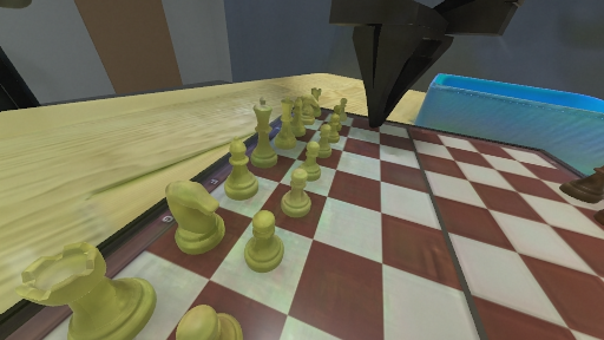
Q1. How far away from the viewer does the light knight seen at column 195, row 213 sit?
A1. 6 cm

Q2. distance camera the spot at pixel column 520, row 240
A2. 8 cm

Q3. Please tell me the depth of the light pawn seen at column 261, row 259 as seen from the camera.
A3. 6 cm

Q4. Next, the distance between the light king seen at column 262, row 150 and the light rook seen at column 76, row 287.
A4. 8 cm

